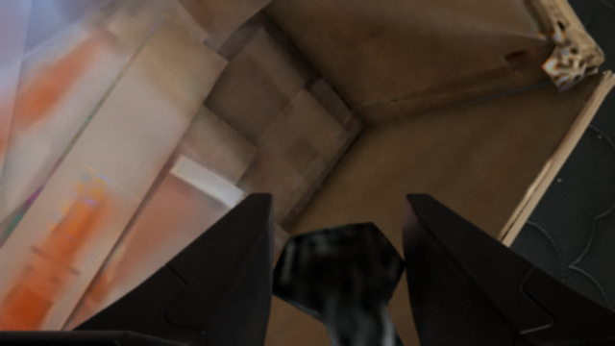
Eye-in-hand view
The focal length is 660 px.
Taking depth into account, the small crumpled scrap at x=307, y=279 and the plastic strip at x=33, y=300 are 254 mm apart.
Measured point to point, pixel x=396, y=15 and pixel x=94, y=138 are 176 mm apart.
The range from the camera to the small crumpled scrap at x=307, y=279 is 121 mm.
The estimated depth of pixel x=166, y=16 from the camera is 394 mm.
